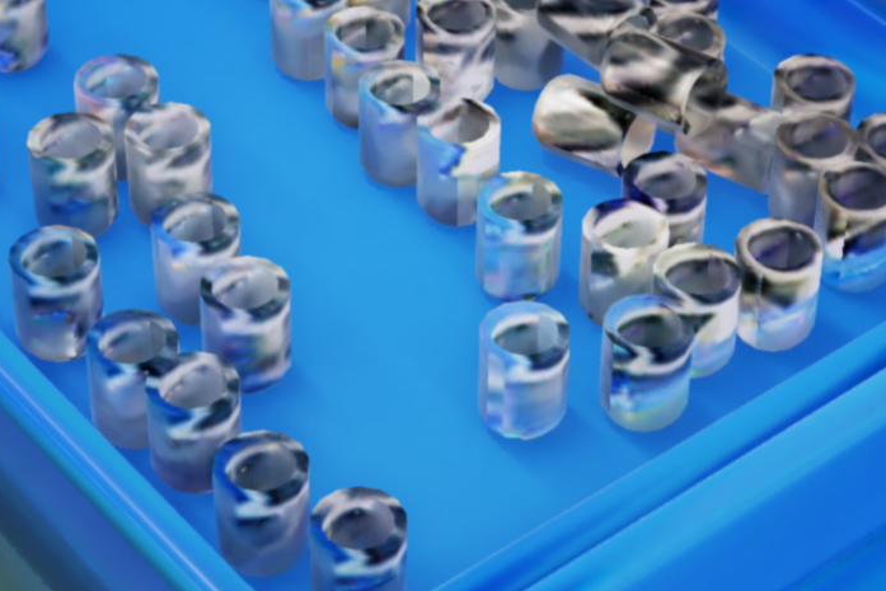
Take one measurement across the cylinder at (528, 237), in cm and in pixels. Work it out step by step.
Actual size ≈ 2.4 cm
Opposite edges: (476, 236), (560, 238)
Size in pixels = √((560 − 476)² + (238 − 236)²) = 84 px
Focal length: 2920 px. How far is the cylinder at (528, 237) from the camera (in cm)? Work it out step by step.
Depth = focal length × actual size / size in pixels = 2920 × 2.4 / 84 = 83.4 cm
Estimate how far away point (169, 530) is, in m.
0.726
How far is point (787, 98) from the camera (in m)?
0.877
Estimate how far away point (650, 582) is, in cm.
70.7
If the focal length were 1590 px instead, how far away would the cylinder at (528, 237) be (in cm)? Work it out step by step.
Depth = focal length × actual size / size in pixels = 1590 × 2.4 / 84 = 45.4 cm
